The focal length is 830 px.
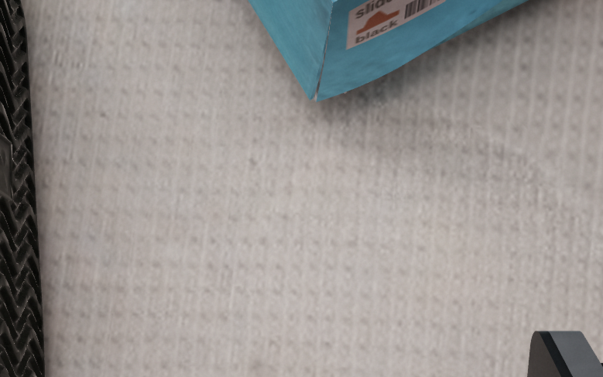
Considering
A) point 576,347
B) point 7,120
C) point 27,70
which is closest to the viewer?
point 576,347

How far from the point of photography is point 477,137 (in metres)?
0.367

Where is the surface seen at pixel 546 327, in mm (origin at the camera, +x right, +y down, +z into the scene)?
(105, 60, 352)

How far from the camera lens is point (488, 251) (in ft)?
1.177

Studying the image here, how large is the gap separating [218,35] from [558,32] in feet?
0.500

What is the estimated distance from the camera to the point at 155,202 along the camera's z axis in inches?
14.67

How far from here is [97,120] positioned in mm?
380

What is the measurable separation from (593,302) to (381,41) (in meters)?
0.148

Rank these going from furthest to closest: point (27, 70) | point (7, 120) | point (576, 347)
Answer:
point (27, 70) > point (7, 120) > point (576, 347)

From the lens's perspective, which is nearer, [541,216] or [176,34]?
[541,216]

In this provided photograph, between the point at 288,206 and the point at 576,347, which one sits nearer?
the point at 576,347

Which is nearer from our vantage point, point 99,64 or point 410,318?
point 410,318

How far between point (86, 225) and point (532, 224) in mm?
196

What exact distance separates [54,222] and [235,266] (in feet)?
0.274

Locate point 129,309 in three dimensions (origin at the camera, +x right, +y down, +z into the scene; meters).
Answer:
(-0.075, 0.053, 0.366)

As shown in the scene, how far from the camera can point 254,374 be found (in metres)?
0.357

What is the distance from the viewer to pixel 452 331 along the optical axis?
1.162ft

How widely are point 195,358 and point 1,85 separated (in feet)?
0.459

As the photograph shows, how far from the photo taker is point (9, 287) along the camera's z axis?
13.01 inches

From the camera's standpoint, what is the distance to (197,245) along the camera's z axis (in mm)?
368

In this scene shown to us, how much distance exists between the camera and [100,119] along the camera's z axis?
38.0 centimetres

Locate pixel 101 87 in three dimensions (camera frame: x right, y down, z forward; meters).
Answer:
(-0.090, -0.046, 0.382)

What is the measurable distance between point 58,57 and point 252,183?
0.106m
